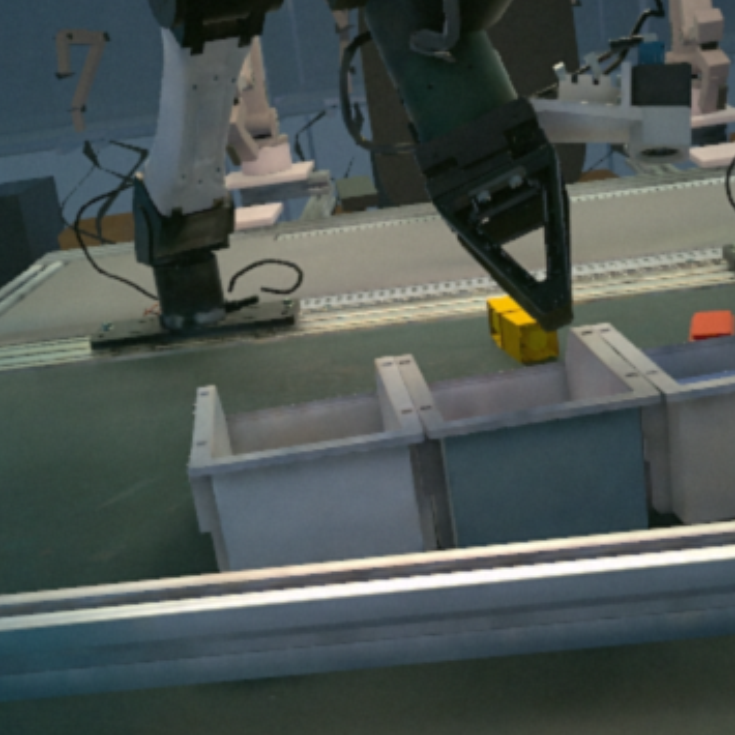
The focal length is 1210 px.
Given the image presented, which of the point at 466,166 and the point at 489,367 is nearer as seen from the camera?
the point at 466,166

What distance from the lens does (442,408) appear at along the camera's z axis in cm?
76.8

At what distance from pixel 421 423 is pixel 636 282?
1.888 feet

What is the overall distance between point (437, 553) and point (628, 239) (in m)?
0.927

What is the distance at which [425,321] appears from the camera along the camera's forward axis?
1.122m

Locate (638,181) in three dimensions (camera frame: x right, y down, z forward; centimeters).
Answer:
(36.4, -25.0, 163.7)

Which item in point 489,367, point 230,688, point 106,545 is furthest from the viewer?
point 489,367

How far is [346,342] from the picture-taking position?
1.074 meters

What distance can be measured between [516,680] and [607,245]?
33.05 inches

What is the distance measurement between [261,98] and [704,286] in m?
0.970

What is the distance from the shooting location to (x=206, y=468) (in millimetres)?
597

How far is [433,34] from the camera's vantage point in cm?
64.0

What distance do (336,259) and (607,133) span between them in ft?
2.539

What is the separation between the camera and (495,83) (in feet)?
2.157

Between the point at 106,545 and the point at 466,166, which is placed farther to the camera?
the point at 106,545

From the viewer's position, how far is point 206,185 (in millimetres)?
1069

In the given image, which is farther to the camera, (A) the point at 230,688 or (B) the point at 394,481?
(B) the point at 394,481

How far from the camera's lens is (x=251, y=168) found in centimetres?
190.1

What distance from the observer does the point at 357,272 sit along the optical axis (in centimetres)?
133.9

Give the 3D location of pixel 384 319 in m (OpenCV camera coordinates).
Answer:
(0.016, -0.045, 1.143)

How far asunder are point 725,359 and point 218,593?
1.460 feet

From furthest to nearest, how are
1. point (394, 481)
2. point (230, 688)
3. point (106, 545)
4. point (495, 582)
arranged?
point (106, 545)
point (394, 481)
point (230, 688)
point (495, 582)

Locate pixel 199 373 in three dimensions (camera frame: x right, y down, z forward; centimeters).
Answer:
(-14.5, 0.5, 104.4)
